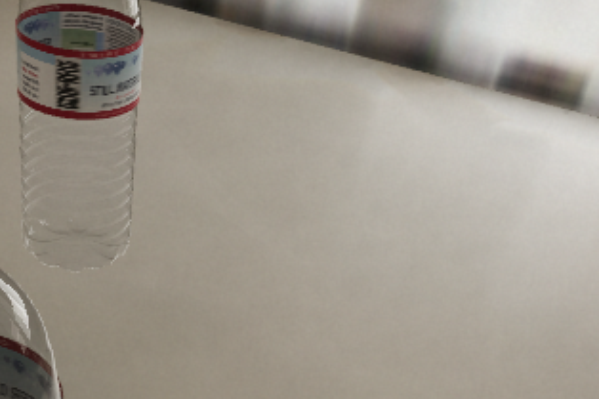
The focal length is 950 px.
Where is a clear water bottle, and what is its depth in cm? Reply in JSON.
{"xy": [92, 174], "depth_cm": 50.5}
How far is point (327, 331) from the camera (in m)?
0.533
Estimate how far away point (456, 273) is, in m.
0.601
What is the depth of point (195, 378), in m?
0.484
